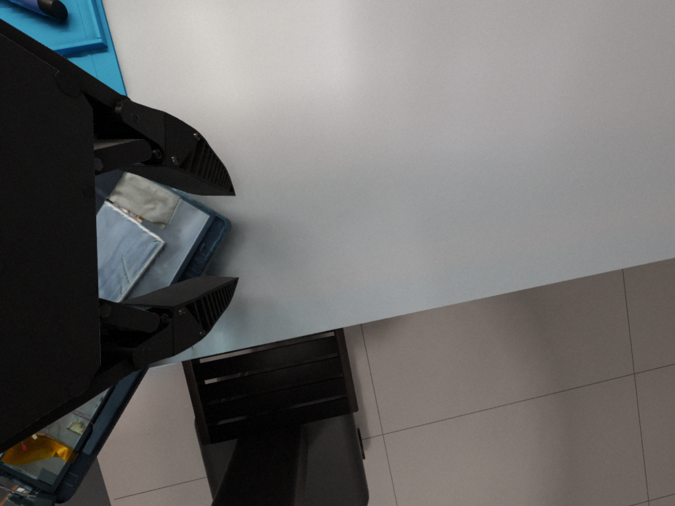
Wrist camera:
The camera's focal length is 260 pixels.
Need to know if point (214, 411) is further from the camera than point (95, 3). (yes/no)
Yes

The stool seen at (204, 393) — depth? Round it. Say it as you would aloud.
Fifty-six centimetres

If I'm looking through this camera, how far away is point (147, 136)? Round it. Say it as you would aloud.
Ten centimetres

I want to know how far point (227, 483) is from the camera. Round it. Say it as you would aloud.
Fifty-eight centimetres

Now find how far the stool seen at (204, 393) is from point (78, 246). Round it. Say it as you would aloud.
Sixty-three centimetres

